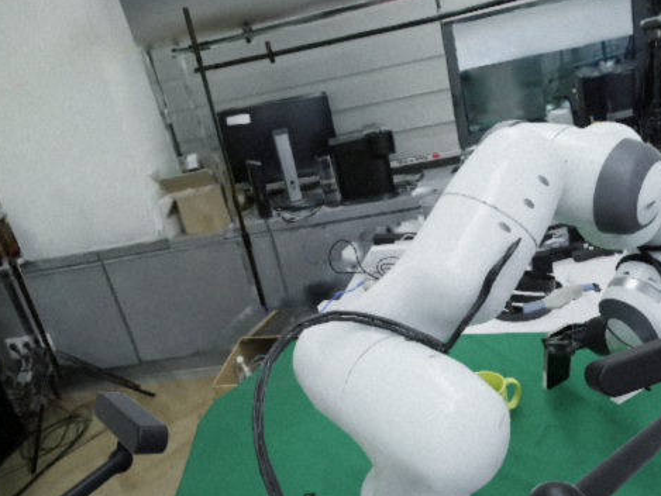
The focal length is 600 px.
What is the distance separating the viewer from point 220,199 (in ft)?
9.04

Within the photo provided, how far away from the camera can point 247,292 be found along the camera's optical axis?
2.90m

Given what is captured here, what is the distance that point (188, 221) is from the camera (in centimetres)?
269.1

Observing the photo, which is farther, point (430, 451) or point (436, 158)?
point (436, 158)

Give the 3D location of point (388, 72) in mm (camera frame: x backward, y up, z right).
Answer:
(-2744, 822, 271)

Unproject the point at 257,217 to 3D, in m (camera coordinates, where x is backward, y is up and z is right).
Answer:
(-2.839, 0.146, -0.348)

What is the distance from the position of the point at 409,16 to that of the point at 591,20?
823mm

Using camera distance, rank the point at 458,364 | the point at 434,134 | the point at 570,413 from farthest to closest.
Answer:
the point at 434,134 > the point at 570,413 > the point at 458,364

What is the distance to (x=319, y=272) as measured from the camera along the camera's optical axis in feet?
9.21

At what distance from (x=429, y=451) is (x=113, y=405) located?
16.29 inches

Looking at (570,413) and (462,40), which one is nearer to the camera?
(570,413)

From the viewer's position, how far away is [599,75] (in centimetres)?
239.2

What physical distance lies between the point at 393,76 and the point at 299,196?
721 mm

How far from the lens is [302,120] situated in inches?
110.55

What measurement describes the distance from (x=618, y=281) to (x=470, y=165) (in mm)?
499

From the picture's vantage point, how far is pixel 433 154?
2.86 meters

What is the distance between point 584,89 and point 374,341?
2.25 m

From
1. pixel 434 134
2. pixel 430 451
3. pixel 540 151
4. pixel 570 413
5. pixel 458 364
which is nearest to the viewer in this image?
pixel 430 451

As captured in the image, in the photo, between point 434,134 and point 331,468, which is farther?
point 434,134

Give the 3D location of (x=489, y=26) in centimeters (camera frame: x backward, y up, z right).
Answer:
(-268.8, 102.6, 73.6)

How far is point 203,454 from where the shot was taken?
1.37 metres

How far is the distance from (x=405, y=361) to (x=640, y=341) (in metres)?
0.59

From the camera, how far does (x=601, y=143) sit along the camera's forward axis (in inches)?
24.32
